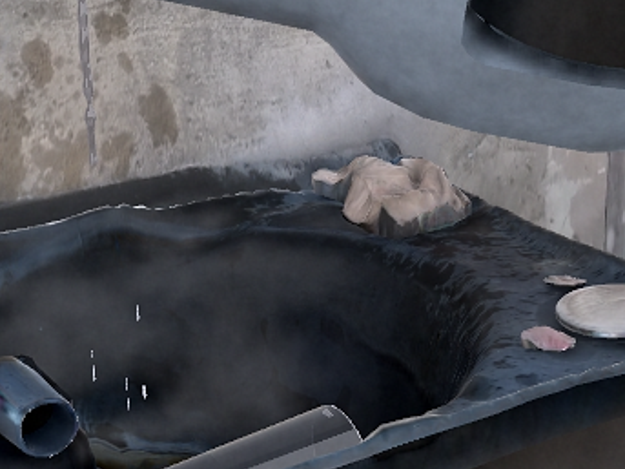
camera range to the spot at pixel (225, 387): 121 centimetres
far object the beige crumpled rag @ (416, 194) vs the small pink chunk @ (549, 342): the beige crumpled rag
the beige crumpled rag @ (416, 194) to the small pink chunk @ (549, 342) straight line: 26 centimetres
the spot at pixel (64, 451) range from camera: 74 centimetres
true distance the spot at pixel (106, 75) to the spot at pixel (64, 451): 53 centimetres
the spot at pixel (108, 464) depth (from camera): 115 centimetres
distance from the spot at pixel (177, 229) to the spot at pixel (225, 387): 15 centimetres
